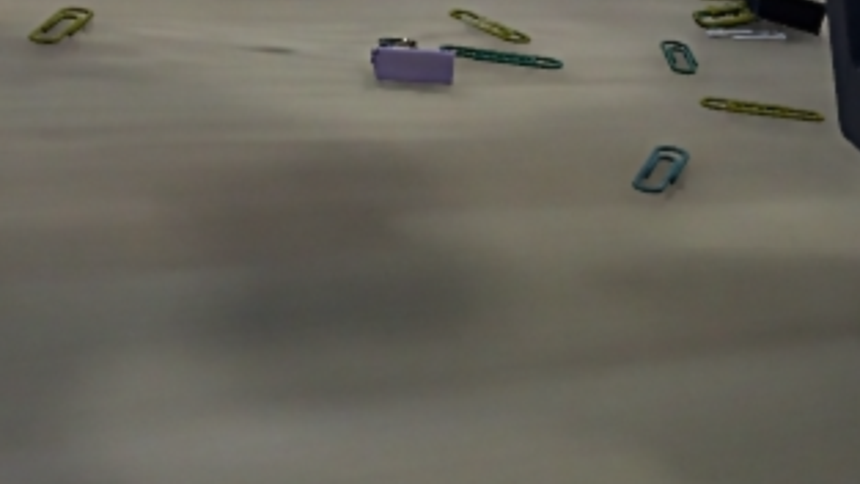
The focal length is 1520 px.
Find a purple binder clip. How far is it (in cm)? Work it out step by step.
Pixel: (440, 70)
Endpoints: (371, 59), (452, 63)
Size in pixels = sqrt((452 - 371)**2 + (63 - 59)**2) = 81 px
Real size ~ 2.0 cm
Distance = focal length * real size / size in pixels = 1520 * 2.0 / 81 = 37.5 cm
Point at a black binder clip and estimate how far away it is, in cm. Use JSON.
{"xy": [773, 4], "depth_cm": 48.3}
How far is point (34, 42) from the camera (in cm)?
36.7
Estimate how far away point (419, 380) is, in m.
0.235
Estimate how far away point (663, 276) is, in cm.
28.9
